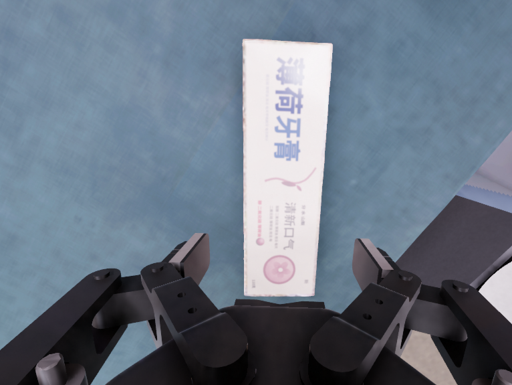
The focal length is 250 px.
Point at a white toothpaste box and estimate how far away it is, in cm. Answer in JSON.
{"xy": [273, 258], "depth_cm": 20.3}
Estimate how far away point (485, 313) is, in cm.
8.2
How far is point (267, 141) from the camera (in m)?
0.18
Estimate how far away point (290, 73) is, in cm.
16.9
